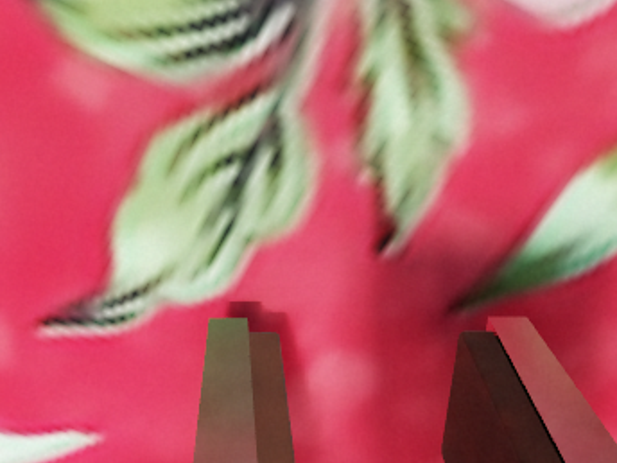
the spot at (531, 454) camera distance (m): 0.072
the spot at (458, 401) z-depth (m): 0.090
depth to the spot at (472, 402) (m): 0.085
the spot at (528, 410) depth from viewpoint (m): 0.078
